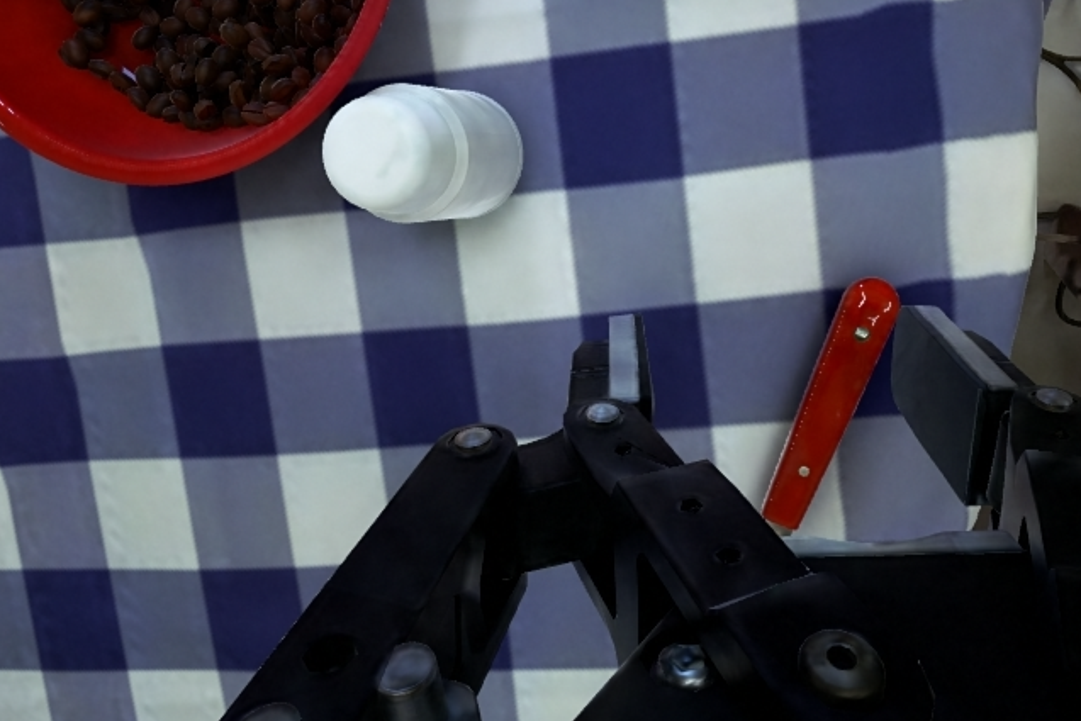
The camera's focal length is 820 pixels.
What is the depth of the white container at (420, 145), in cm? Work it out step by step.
Actual size ≈ 3.8 cm
Edges: (422, 86), (422, 221)
Size in pixels = 221 − 86 = 135 px
Distance from the camera = focal length × actual size ÷ size in pixels = 820 × 3.8 ÷ 135 = 23.1 cm
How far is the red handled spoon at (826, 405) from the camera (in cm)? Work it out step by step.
Actual size ≈ 1.6 cm
Edges: (802, 396), (851, 415)
Size in pixels = √((851 − 802)² + (415 − 396)²) = 53 px
Distance from the camera = focal length × actual size ÷ size in pixels = 820 × 1.6 ÷ 53 = 24.8 cm
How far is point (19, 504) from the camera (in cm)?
33.0
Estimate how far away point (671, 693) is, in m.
0.076
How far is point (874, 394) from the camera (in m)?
0.271
